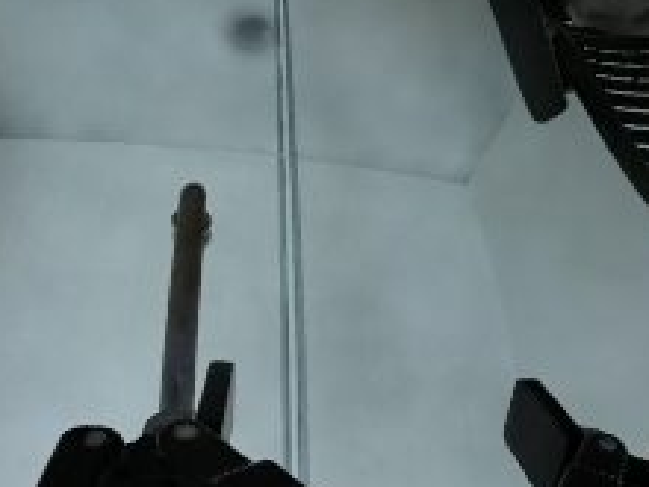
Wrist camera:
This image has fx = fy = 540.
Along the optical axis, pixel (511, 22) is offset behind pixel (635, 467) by 41.0 centimeters.
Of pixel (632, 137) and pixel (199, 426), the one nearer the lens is pixel (199, 426).
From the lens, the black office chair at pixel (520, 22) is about 52.2 centimeters away.
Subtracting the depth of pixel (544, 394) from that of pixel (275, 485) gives -5.9 centimeters.
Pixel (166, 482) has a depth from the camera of 10.0 centimeters.
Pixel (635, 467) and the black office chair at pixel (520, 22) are 51.7 centimeters apart.
